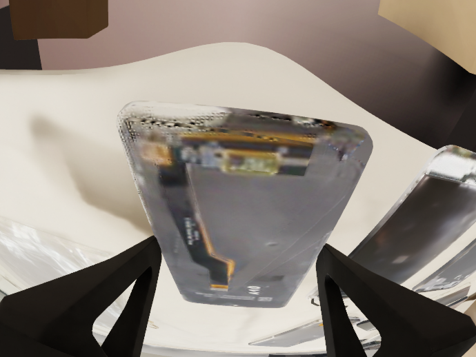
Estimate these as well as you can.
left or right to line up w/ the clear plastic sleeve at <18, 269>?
left
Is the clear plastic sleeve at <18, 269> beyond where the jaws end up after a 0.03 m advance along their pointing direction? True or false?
False
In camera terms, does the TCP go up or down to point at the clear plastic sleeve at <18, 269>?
down
